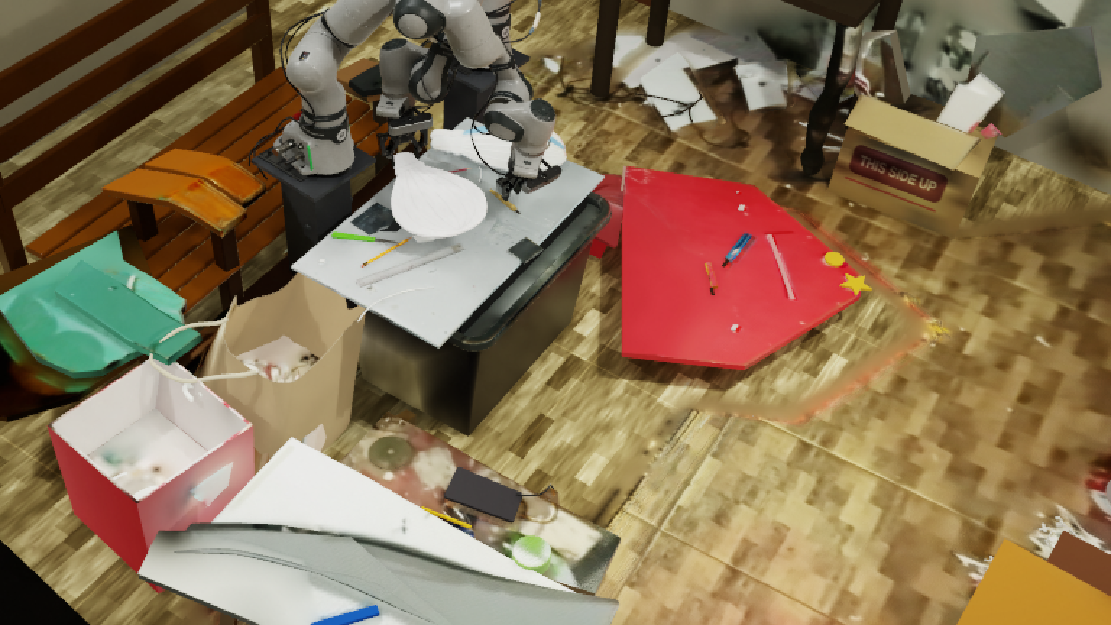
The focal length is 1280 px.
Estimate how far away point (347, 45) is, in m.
3.165
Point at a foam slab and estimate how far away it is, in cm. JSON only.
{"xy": [196, 573], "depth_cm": 259.2}
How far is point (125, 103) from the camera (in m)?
3.704
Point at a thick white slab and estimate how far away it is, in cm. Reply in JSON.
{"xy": [308, 483], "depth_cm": 280.3}
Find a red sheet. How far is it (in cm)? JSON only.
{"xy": [658, 201], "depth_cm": 415.0}
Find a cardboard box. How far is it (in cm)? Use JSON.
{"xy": [907, 172], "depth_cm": 430.3}
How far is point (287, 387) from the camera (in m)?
3.224
